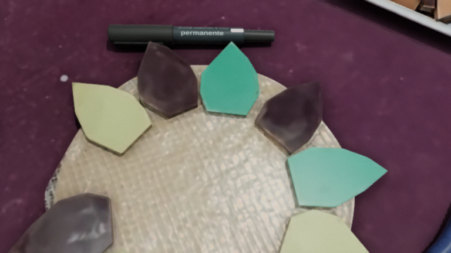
<question>Looking at this photo, is the white foam tray located at (440, 28) or the teal petal tile located at (336, 169) farther from where the picture was taken?
(1) the white foam tray
(2) the teal petal tile</question>
<answer>(1) the white foam tray</answer>
<question>How wide do my fingers need to spread to hold the pale green petal tile located at (112, 123)?
(1) 84mm
(2) 42mm</question>
<answer>(2) 42mm</answer>
<question>How wide does the hand have to open to take the teal petal tile located at (336, 169)?
(1) 27mm
(2) 42mm
(3) 11mm
(4) 17mm</question>
<answer>(2) 42mm</answer>
<question>I'm about to grab the dark purple petal tile located at (293, 125). How wide is it?
(1) 40mm
(2) 24mm</question>
<answer>(1) 40mm</answer>
<question>At what distance from the camera does the dark purple petal tile located at (293, 125) appear?
(1) 85mm
(2) 145mm
(3) 416mm
(4) 245mm</question>
<answer>(4) 245mm</answer>
<question>What depth does the camera see the pale green petal tile located at (112, 123) at?
(1) 136mm
(2) 241mm
(3) 76mm</question>
<answer>(2) 241mm</answer>
<question>In the actual world, the teal petal tile located at (336, 169) is how far from the dark purple petal tile located at (293, 125)?
(1) 43mm
(2) 29mm</question>
<answer>(1) 43mm</answer>
